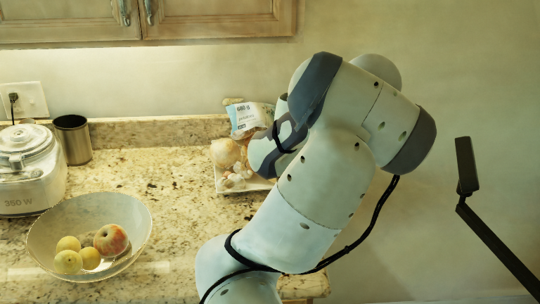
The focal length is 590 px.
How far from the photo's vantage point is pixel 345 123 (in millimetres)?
779

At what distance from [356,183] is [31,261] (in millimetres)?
1039

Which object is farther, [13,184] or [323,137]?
[13,184]

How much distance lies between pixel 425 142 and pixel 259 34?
2.217 ft

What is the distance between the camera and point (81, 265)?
1.377 m

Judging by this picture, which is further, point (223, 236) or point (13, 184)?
point (13, 184)

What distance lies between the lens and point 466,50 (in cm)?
180.9

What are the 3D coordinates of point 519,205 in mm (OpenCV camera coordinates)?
(926, 200, 2196)

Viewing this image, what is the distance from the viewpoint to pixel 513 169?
6.868ft

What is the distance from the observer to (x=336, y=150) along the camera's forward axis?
0.732m

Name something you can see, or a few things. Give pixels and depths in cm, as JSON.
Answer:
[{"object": "metal cup", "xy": [74, 148], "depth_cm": 175.7}, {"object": "white garlic bulb", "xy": [238, 179], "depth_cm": 166.9}, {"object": "pale yellow fruit", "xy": [62, 260], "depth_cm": 135.4}, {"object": "onion", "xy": [221, 155], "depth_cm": 171.5}]

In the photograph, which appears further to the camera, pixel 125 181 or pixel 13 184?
pixel 125 181

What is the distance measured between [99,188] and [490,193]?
53.83 inches

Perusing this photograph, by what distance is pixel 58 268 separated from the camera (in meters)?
1.355

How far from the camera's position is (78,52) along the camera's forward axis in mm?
1708

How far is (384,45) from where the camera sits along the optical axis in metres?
1.777

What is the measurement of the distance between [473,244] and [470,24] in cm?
92.7

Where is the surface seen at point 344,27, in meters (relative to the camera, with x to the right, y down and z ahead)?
(0.218, -0.364, 1.733)
